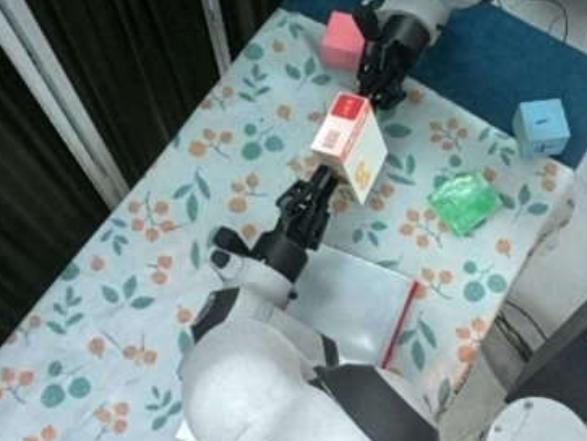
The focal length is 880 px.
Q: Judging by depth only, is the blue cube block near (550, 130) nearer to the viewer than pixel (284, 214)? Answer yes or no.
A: No.
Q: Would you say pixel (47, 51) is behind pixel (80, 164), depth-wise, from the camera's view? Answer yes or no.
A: No.
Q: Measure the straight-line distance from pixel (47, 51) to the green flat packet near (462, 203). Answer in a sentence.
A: A string stretched from pixel (47, 51) to the green flat packet near (462, 203) would measure 0.67 metres.
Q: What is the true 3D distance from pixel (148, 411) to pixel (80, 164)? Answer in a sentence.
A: The vector from pixel (148, 411) to pixel (80, 164) has a length of 0.47 metres.
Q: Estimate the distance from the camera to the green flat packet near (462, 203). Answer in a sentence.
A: From where the picture was taken, the green flat packet near (462, 203) is about 1.39 metres away.
